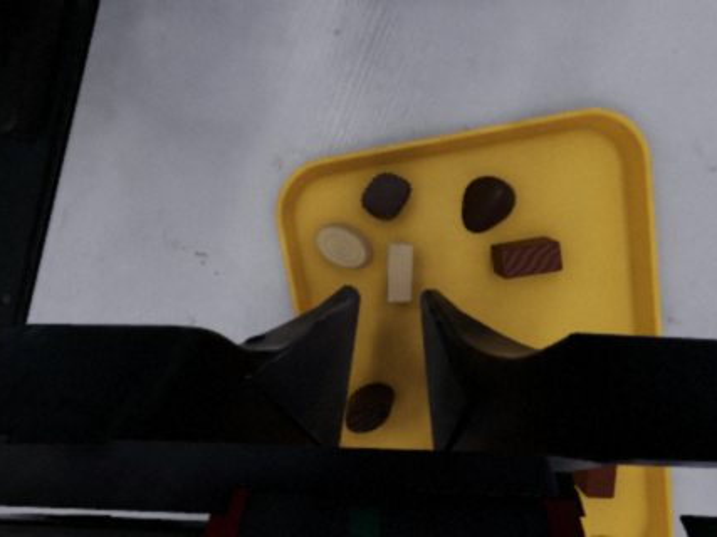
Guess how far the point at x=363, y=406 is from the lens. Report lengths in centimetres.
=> 18.4 centimetres
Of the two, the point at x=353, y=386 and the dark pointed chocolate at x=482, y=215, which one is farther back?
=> the point at x=353, y=386
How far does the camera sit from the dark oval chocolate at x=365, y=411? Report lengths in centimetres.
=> 18.4 centimetres
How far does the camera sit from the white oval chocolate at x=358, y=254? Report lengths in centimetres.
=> 17.8 centimetres
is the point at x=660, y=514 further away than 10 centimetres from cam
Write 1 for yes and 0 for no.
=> 1
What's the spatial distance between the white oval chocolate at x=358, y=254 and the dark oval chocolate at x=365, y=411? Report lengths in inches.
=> 4.0 inches
